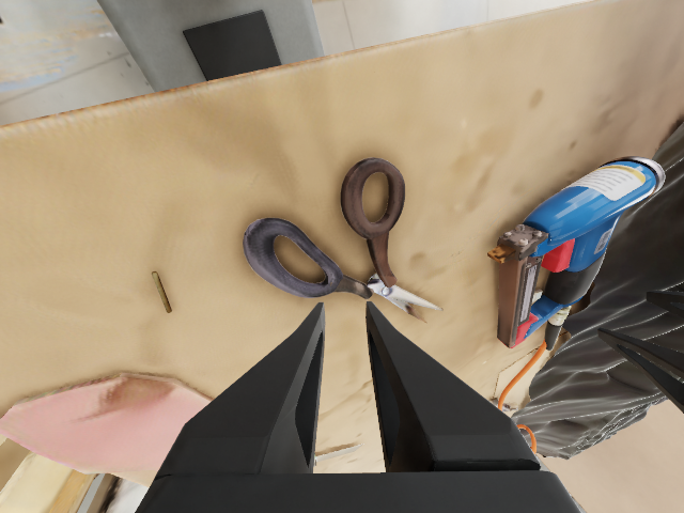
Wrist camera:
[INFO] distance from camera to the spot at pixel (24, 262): 4.0 inches
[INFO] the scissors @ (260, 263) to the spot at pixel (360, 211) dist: 2.8 inches
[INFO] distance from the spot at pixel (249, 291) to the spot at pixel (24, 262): 4.0 inches
